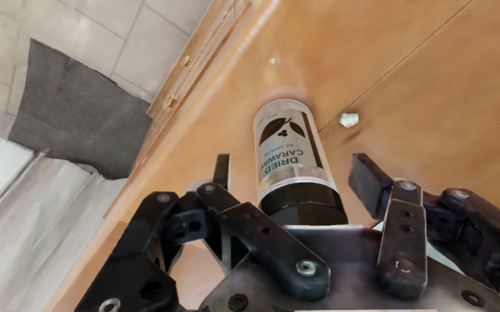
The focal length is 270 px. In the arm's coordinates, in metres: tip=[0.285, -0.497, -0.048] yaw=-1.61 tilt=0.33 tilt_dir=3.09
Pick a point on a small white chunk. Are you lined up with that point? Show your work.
Small white chunk: pixel (344, 121)
Where the gripper would land: (281, 127)
Error right in the picture ~ 0.045 m
Error up in the picture ~ 0.008 m
Picture right, in the arm's axes = (cos(yaw), sin(yaw)) = (cos(-1.61), sin(-1.61)) = (-0.039, -0.999)
Picture up, in the arm's axes = (-sin(yaw), cos(yaw)) = (0.999, -0.039)
Move = error right * picture right + error up * picture up = 0.045 * (-0.039, -0.999) + 0.008 * (0.999, -0.039) = (0.006, -0.045) m
New position = tip + move = (0.285, -0.497) + (0.006, -0.045) = (0.291, -0.542) m
Length of the move = sqrt(0.006**2 + (-0.045)**2) = 0.045 m
Lined up (within 0.02 m)? 0.045 >= 0.02, so no
